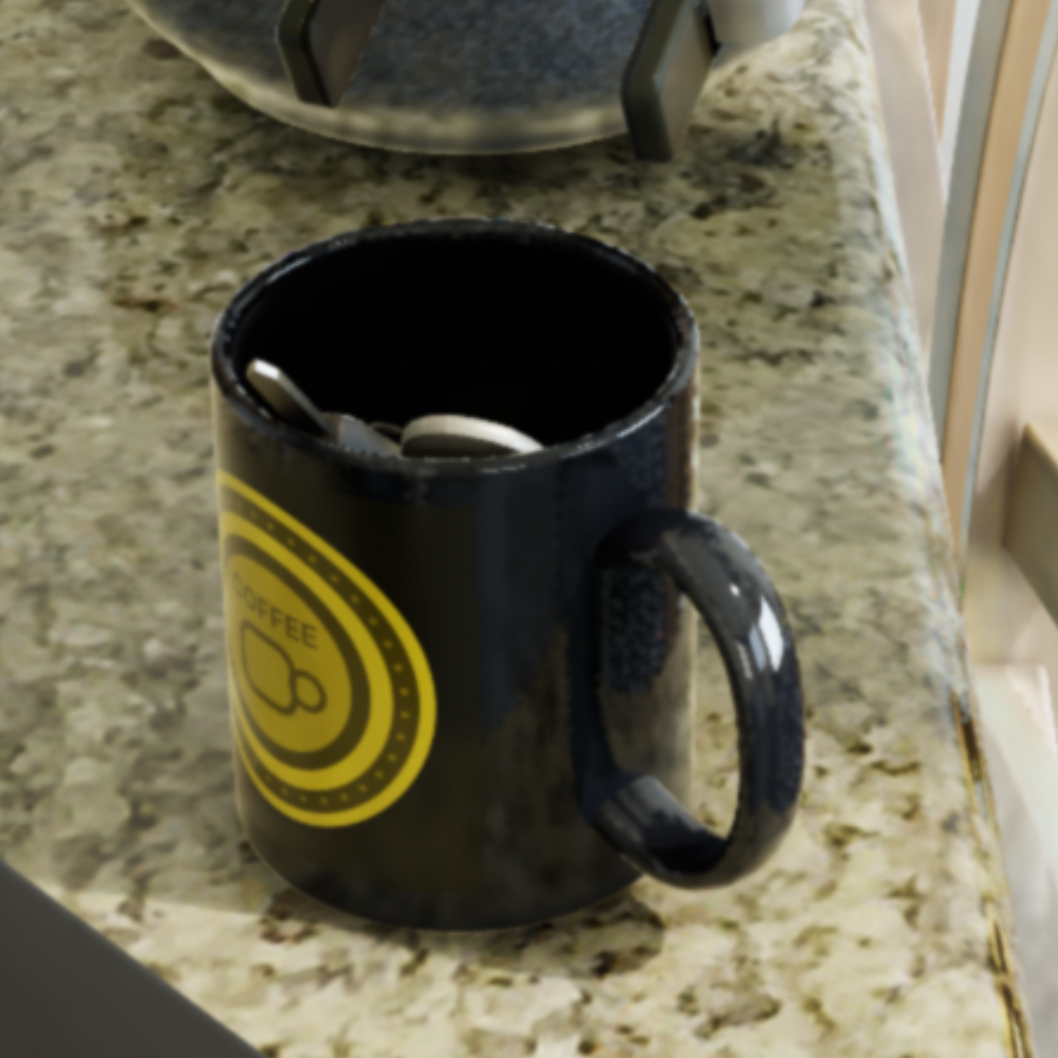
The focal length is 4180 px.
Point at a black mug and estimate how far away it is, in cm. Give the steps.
Position in the image: (399, 698)
Edge pixels: (487, 218), (531, 924)
Size in pixels = √((531 - 487)² + (924 - 218)²) = 707 px
Actual size ≈ 12.5 cm
Depth = focal length × actual size / size in pixels = 4180 × 12.5 / 707 = 73.9 cm
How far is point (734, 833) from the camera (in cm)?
69.4
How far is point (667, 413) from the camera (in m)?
0.693
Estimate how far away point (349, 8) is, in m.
0.711
